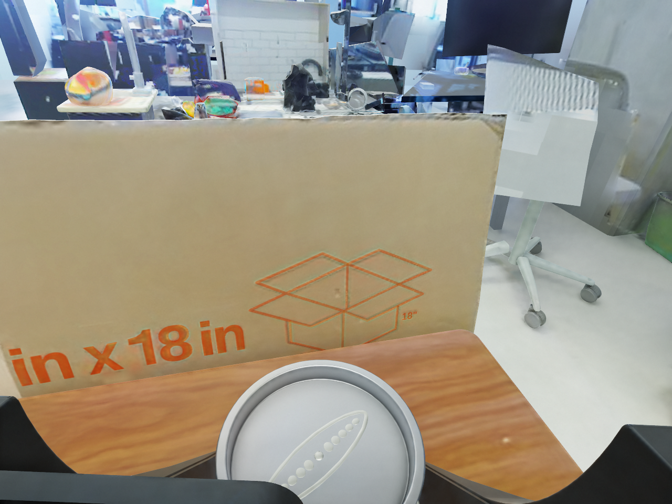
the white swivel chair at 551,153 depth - 118.2 centimetres
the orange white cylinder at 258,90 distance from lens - 178.8 centimetres
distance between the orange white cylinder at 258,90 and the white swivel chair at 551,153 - 130.7 centimetres
